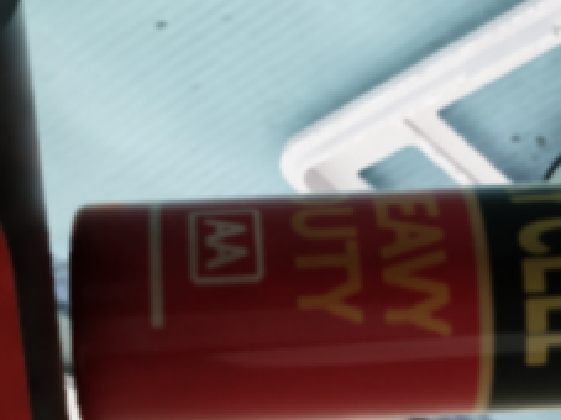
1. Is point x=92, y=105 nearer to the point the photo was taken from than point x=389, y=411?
no
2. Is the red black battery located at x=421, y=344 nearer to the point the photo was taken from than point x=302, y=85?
yes
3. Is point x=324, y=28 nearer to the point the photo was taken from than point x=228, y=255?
no
